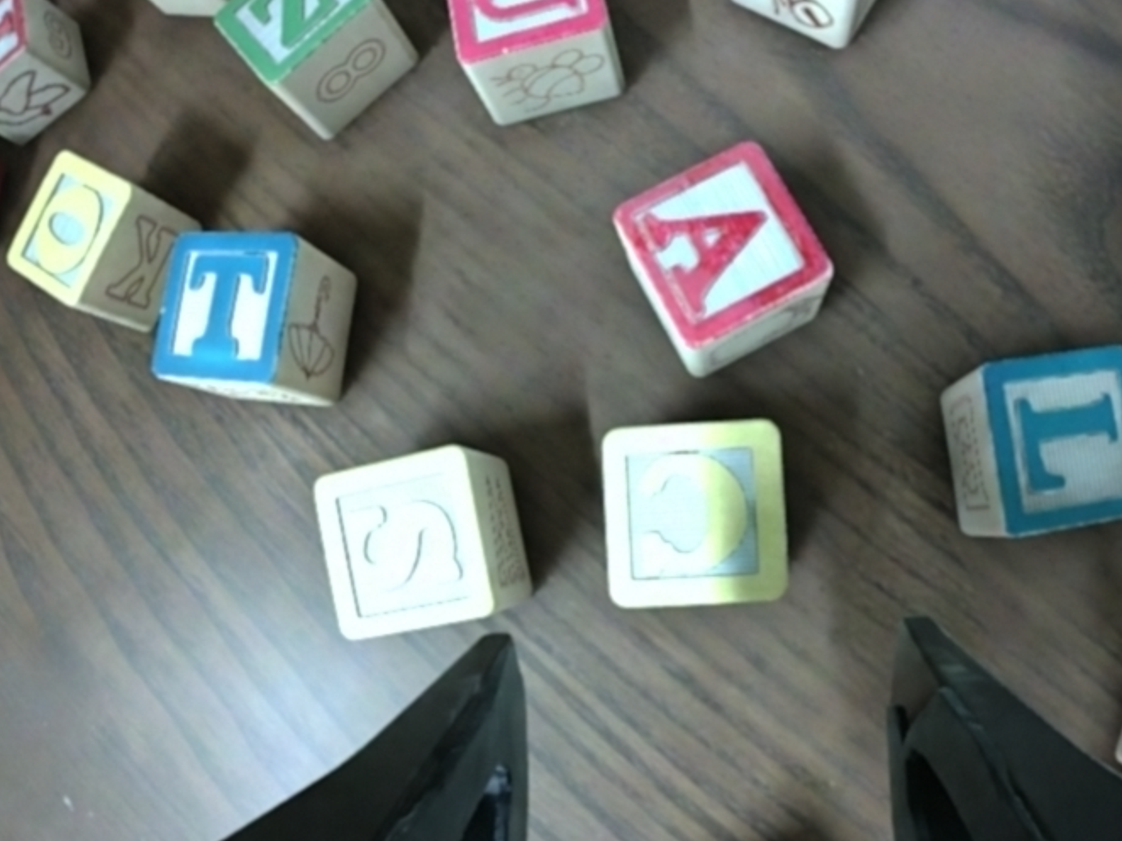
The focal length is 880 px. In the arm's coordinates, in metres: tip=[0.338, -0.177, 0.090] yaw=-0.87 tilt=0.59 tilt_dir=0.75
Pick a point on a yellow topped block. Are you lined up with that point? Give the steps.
Yellow topped block: at (707, 490)
Spot straight below the gripper: (715, 609)
Offset right in the picture ≈ -0.001 m
Offset up in the picture ≈ 0.023 m
Picture right, in the arm's axes = (cos(yaw), sin(yaw)) = (cos(-0.87), sin(-0.87)) = (0.645, -0.764)
Picture up, in the arm's axes = (-sin(yaw), cos(yaw)) = (0.764, 0.645)
Move = offset right * picture right + offset up * picture up = -0.001 * (0.645, -0.764) + 0.023 * (0.764, 0.645) = (0.017, 0.016) m
Target = tip + move = (0.338, -0.177) + (0.017, 0.016) = (0.355, -0.161) m
Distance to move = sqrt(0.017^2 + 0.016^2) = 0.023 m
Lined up (within 0.02 m)? 0.023 >= 0.02, so no
